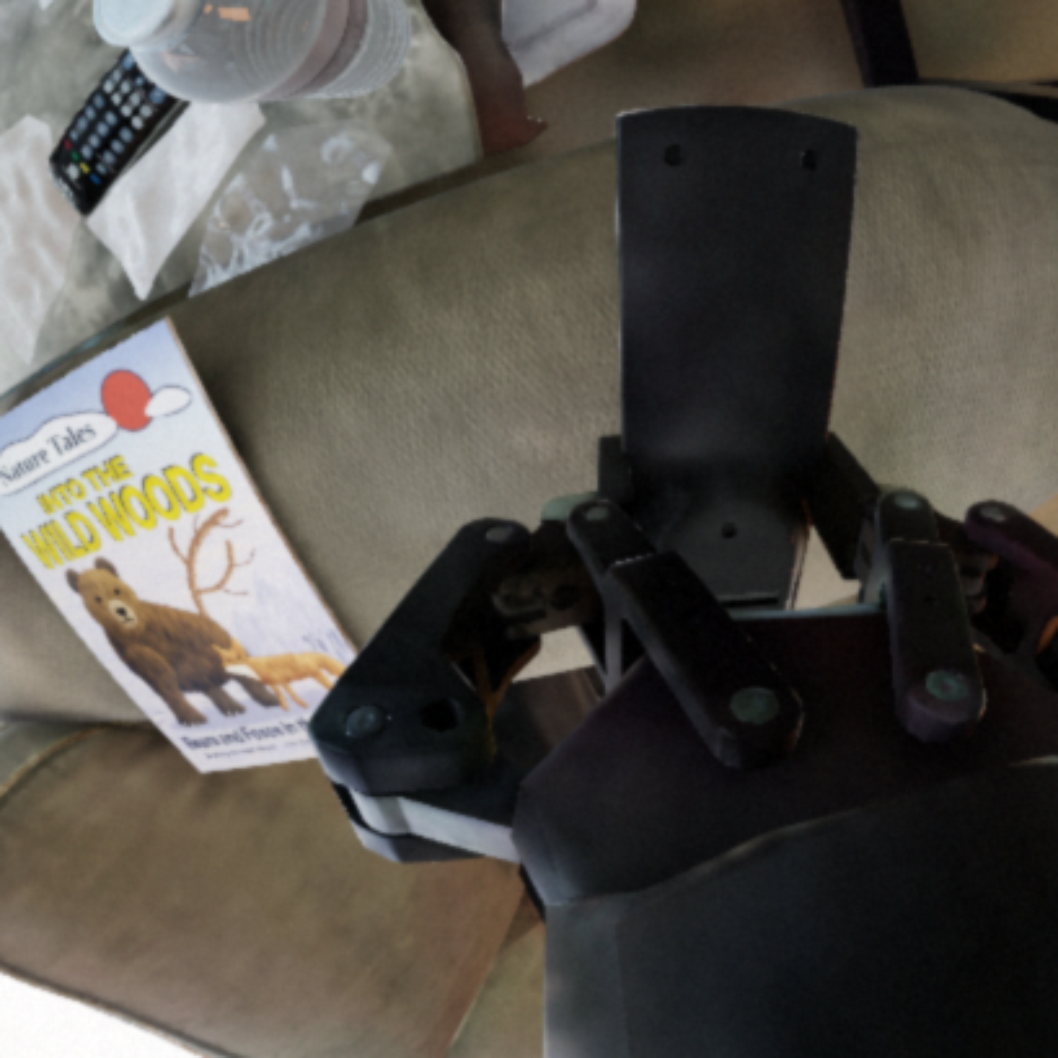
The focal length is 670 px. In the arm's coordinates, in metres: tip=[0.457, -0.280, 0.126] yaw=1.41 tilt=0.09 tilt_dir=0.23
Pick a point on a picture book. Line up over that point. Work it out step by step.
Picture book: at (76, 500)
Going straight down, the gripper lands at: (678, 368)
Error right in the picture ≈ -0.255 m
Error up in the picture ≈ -0.033 m
Picture right, in the arm's axes = (cos(yaw), sin(yaw)) = (cos(1.41), sin(1.41)) = (0.160, 0.987)
Picture up, in the arm's axes = (-sin(yaw), cos(yaw)) = (-0.987, 0.160)
Move = error right · picture right + error up · picture up = -0.255 · (0.160, 0.987) + (-0.033) · (-0.987, 0.160) = (-0.008, -0.257) m
New position = tip + move = (0.457, -0.280) + (-0.008, -0.257) = (0.449, -0.537) m
Distance to move = √((-0.008)² + (-0.257)²) = 0.257 m
Lined up before moving (within 0.02 m)? 0.257 ≥ 0.02, so no
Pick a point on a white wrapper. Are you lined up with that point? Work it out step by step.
White wrapper: at (195, 166)
Going straight down, the gripper lands at: (678, 368)
Error right in the picture ≈ -0.229 m
Error up in the picture ≈ 0.085 m
Picture right, in the arm's axes = (cos(yaw), sin(yaw)) = (cos(1.41), sin(1.41)) = (0.160, 0.987)
Picture up, in the arm's axes = (-sin(yaw), cos(yaw)) = (-0.987, 0.160)
Move = error right · picture right + error up · picture up = -0.229 · (0.160, 0.987) + 0.085 · (-0.987, 0.160) = (-0.121, -0.212) m
New position = tip + move = (0.457, -0.280) + (-0.121, -0.212) = (0.336, -0.492) m
Distance to move = √((-0.121)² + (-0.212)²) = 0.244 m
Lined up (within 0.02 m)? 0.244 ≥ 0.02, so no
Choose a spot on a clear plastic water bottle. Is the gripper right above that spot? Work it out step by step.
Clear plastic water bottle: at (259, 32)
Going straight down, the gripper lands at: (678, 368)
Error right in the picture ≈ -0.117 m
Error up in the picture ≈ 0.121 m
Picture right, in the arm's axes = (cos(yaw), sin(yaw)) = (cos(1.41), sin(1.41)) = (0.160, 0.987)
Picture up, in the arm's axes = (-sin(yaw), cos(yaw)) = (-0.987, 0.160)
Move = error right · picture right + error up · picture up = -0.117 · (0.160, 0.987) + 0.121 · (-0.987, 0.160) = (-0.138, -0.096) m
New position = tip + move = (0.457, -0.280) + (-0.138, -0.096) = (0.319, -0.376) m
Distance to move = √((-0.138)² + (-0.096)²) = 0.168 m
Lined up (within 0.02 m)? 0.168 ≥ 0.02, so no
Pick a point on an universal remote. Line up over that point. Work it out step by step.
Universal remote: at (76, 174)
Going straight down, the gripper lands at: (678, 368)
Error right in the picture ≈ -0.305 m
Error up in the picture ≈ 0.100 m
Picture right, in the arm's axes = (cos(yaw), sin(yaw)) = (cos(1.41), sin(1.41)) = (0.160, 0.987)
Picture up, in the arm's axes = (-sin(yaw), cos(yaw)) = (-0.987, 0.160)
Move = error right · picture right + error up · picture up = -0.305 · (0.160, 0.987) + 0.100 · (-0.987, 0.160) = (-0.148, -0.285) m
New position = tip + move = (0.457, -0.280) + (-0.148, -0.285) = (0.309, -0.565) m
Distance to move = √((-0.148)² + (-0.285)²) = 0.321 m
Lined up before moving (within 0.02 m)? 0.321 ≥ 0.02, so no
